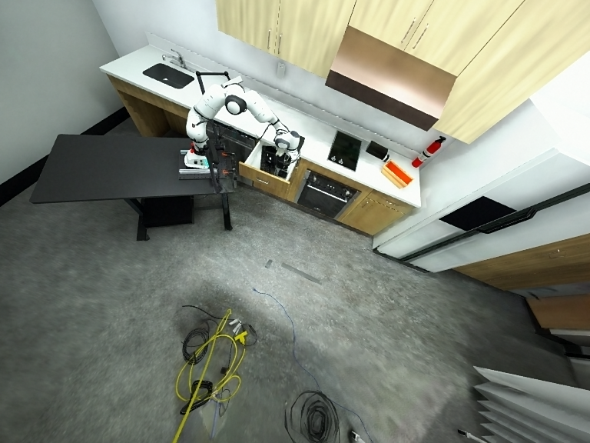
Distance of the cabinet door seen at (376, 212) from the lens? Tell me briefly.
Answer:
2.01 m or so.
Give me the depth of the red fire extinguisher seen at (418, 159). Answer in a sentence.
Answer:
I'd estimate 1.92 m.
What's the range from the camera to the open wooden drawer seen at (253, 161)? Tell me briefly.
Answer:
Somewhere near 1.71 m.
